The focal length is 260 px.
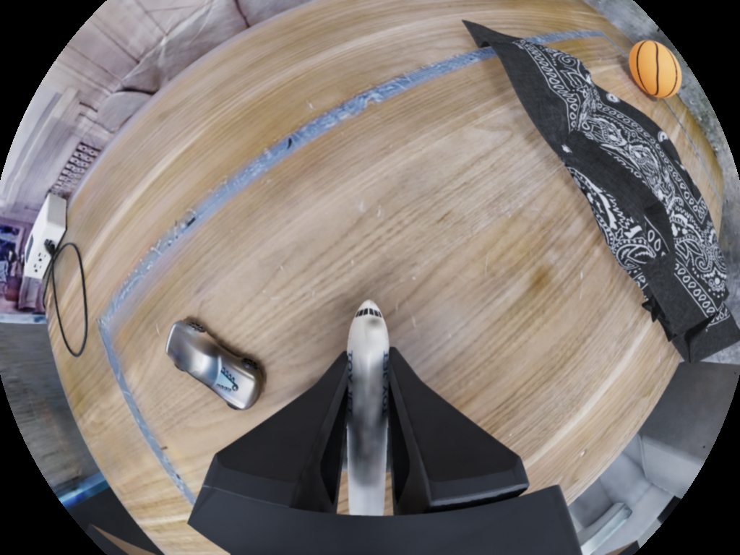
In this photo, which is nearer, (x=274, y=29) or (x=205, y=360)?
(x=205, y=360)

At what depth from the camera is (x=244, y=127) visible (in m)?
0.205

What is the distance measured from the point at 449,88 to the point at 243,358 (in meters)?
0.298

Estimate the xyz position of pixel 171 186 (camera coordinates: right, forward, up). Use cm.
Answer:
(-20.0, 20.2, 9.2)

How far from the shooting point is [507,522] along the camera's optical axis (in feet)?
0.086

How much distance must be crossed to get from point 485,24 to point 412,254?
0.363 meters

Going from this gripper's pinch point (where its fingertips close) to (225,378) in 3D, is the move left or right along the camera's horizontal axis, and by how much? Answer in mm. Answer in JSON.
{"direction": "left", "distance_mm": 104}

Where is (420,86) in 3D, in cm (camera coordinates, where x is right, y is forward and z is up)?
(4.8, 20.4, 18.3)

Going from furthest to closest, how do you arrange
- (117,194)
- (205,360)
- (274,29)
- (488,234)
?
(274,29), (117,194), (488,234), (205,360)

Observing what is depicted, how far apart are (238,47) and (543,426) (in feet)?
1.790

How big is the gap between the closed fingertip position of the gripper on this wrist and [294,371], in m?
0.091

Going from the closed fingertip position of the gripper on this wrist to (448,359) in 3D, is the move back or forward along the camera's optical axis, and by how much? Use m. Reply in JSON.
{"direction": "forward", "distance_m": 0.063}

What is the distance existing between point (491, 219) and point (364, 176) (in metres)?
0.104

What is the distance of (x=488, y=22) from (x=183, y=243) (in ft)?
1.555

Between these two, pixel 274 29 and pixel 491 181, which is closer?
pixel 491 181

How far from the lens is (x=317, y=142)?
0.652 feet

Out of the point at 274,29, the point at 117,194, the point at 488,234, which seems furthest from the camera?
the point at 274,29

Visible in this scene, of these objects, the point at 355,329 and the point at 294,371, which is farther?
the point at 294,371

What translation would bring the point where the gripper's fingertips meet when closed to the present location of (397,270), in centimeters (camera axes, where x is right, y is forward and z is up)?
(1.9, 7.2, 4.1)

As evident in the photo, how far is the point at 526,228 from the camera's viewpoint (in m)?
0.184

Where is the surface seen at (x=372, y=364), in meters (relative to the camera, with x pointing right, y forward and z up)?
(0.001, 0.096, -0.033)

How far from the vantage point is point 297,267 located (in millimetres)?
186

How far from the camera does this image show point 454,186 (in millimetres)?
190

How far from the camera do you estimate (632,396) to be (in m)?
0.159

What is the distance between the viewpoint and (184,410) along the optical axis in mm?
176

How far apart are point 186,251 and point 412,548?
0.807 feet

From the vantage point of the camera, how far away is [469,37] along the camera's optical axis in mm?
215
